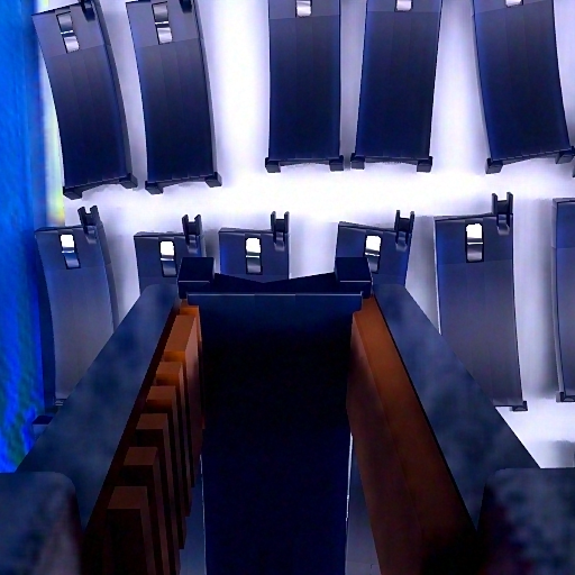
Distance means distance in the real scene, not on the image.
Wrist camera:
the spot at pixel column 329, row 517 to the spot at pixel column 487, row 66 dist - 12 centimetres
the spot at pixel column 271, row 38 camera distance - 16 centimetres
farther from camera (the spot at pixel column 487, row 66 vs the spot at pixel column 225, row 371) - the spot at pixel column 487, row 66
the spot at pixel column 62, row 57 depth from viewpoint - 16 centimetres
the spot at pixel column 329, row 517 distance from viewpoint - 8 centimetres
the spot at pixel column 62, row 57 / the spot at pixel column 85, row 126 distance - 2 centimetres
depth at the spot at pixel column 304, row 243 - 16 centimetres
